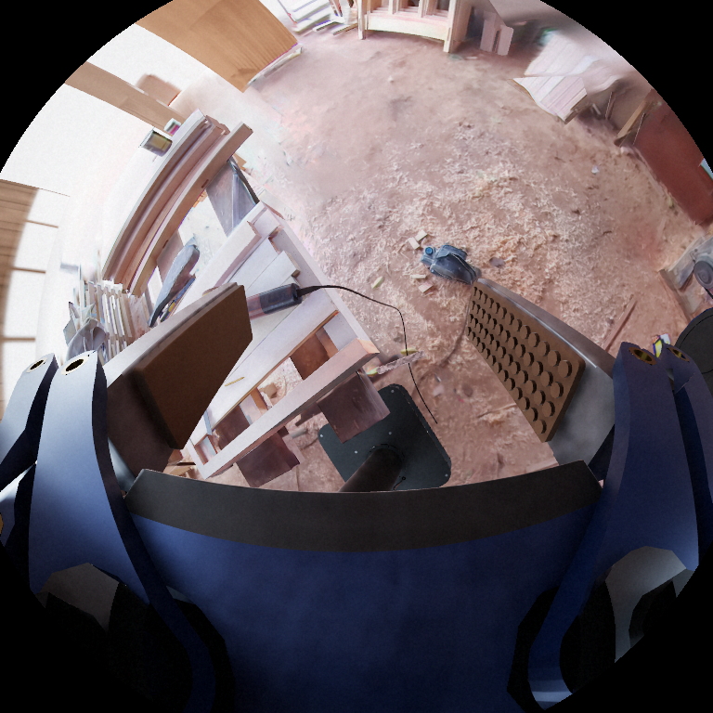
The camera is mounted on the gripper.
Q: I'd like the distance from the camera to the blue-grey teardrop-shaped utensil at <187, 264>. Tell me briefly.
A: Estimated at 35.3 inches.
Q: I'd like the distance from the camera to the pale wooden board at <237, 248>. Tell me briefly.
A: Estimated at 26.9 inches.
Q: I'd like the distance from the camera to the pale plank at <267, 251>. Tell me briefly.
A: Estimated at 26.5 inches.
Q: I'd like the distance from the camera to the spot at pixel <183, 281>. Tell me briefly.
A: Estimated at 36.8 inches.
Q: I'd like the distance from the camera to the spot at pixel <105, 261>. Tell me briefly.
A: Estimated at 41.1 inches.
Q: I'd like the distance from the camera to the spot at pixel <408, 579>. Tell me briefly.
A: Estimated at 0.5 inches.
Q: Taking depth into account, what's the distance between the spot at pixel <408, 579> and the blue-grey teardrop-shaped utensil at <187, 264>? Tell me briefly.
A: approx 46.0 inches
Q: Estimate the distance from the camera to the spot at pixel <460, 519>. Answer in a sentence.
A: I'd estimate 0.7 inches.
